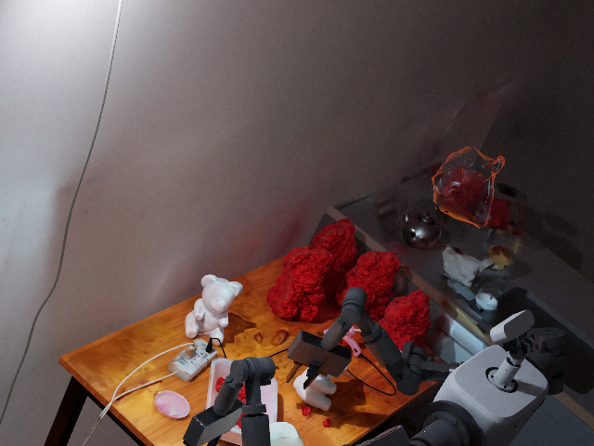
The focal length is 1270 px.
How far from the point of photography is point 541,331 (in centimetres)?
356.9

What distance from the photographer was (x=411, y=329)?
406.0 centimetres

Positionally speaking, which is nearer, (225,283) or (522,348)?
(522,348)

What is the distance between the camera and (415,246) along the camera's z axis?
4533mm

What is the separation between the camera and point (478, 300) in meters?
4.412

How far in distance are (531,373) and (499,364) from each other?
0.093 m

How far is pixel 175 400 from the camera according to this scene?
3.606 metres

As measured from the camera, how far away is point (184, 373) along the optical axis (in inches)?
144.85

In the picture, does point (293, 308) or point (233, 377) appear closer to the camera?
point (233, 377)

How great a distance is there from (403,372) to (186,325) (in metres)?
0.687

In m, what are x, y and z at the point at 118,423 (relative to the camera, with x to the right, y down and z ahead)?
(-0.505, 0.566, 3.592)

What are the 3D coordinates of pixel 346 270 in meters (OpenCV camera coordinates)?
(0.169, 0.163, 4.323)

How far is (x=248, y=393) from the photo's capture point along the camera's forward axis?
318.3 centimetres

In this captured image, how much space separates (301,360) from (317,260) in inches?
20.02

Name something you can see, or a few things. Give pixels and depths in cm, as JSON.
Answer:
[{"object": "round pink dish", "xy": [173, 409], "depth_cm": 357.4}, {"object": "white bear figurine", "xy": [218, 298], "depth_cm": 378.6}, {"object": "metallic kettle", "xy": [414, 230], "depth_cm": 451.6}, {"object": "white power strip", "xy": [176, 362], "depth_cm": 369.5}, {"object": "small white container", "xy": [481, 299], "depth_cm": 440.9}]

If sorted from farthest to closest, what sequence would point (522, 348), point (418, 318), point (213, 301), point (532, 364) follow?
point (418, 318) > point (213, 301) > point (532, 364) > point (522, 348)

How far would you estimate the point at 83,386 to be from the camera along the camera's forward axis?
11.944 feet

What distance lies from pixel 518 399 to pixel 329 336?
2.008ft
